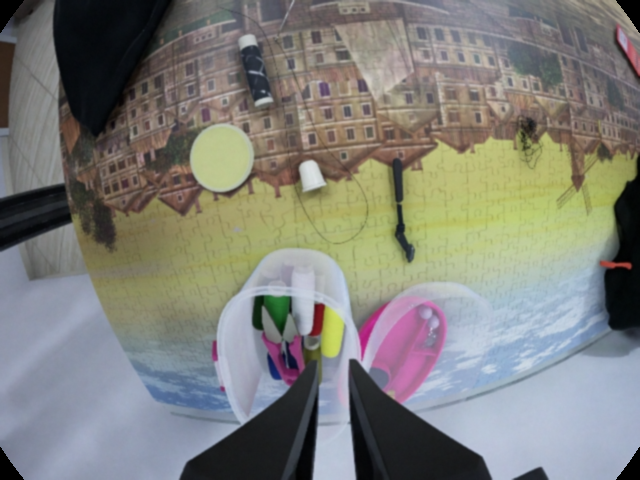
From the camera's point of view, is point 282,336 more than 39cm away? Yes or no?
No
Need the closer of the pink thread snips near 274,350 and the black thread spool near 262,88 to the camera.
Between the black thread spool near 262,88 and the pink thread snips near 274,350, the nearer to the camera turns out to be the black thread spool.
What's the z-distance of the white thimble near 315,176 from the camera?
The white thimble near 315,176 has a depth from the camera of 15.5cm.
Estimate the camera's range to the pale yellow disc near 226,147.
The pale yellow disc near 226,147 sits 16.0cm from the camera.
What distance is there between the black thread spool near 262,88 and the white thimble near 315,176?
As the crow flies, the black thread spool near 262,88 to the white thimble near 315,176 is 6.5cm.
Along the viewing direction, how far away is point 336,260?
Point 336,260 appears at a camera distance of 18.5cm.
